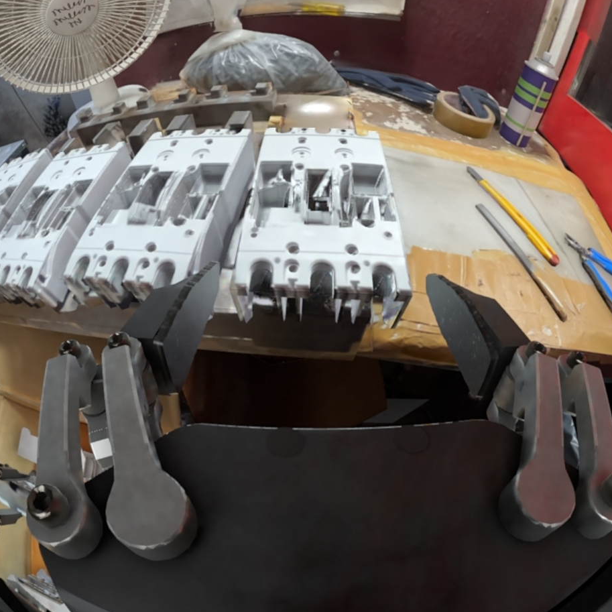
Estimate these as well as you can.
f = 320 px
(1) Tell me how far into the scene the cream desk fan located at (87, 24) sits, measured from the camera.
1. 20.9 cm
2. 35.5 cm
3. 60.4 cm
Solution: 1
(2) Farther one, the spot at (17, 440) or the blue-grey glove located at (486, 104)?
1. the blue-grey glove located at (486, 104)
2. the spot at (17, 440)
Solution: 1
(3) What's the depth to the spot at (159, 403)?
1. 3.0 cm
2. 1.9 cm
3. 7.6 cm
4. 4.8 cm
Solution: 3
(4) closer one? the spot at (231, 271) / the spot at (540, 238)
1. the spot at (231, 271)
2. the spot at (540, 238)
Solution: 1
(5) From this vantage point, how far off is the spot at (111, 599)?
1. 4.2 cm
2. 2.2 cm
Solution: 2
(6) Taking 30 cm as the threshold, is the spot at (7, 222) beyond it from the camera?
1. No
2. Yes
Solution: 1
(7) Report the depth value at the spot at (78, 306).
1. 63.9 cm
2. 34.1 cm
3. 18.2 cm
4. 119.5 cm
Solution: 3
